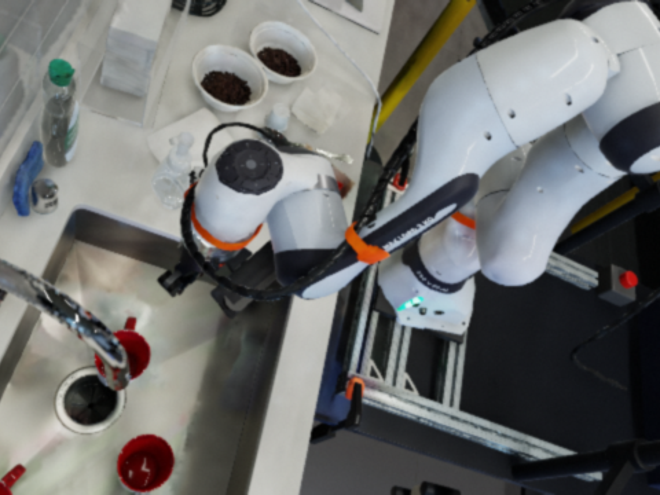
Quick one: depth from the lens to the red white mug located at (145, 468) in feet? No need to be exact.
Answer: 3 feet
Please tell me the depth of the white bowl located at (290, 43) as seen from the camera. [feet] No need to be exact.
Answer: 4 feet
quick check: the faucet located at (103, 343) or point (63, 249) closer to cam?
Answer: the faucet located at (103, 343)
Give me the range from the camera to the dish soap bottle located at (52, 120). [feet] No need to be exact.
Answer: 3 feet
